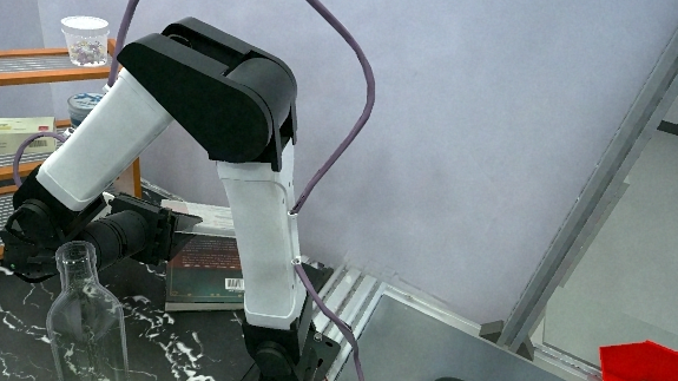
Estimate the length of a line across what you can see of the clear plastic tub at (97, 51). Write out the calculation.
Actual size ≈ 4.1 cm
Opposite edges: (85, 66), (86, 37)
Size in pixels = sqrt((86 - 85)^2 + (66 - 37)^2) = 29 px
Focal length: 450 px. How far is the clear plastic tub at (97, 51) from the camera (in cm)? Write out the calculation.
Distance from the camera = focal length * actual size / size in pixels = 450 * 4.1 / 29 = 63.6 cm
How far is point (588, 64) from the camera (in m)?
0.527
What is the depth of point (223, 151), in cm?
35.3
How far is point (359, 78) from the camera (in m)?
0.629
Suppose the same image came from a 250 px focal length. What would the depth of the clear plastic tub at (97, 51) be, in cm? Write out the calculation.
Distance from the camera = focal length * actual size / size in pixels = 250 * 4.1 / 29 = 35.3 cm
